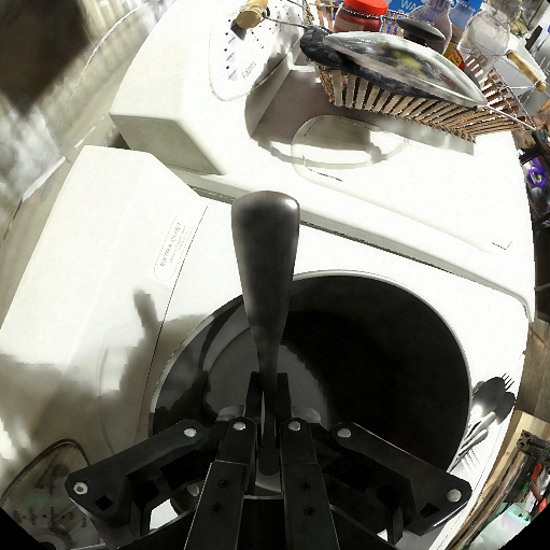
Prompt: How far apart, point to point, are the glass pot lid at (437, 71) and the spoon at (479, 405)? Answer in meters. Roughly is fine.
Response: 0.34 m

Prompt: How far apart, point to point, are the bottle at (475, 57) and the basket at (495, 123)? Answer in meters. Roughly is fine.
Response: 0.09 m

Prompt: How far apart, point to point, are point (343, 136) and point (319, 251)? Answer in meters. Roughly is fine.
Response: 0.14 m

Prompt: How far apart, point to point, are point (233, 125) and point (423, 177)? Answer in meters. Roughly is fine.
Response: 0.22 m

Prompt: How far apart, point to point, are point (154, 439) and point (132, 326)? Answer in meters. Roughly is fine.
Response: 0.14 m

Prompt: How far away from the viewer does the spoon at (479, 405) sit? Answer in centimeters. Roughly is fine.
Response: 20 cm

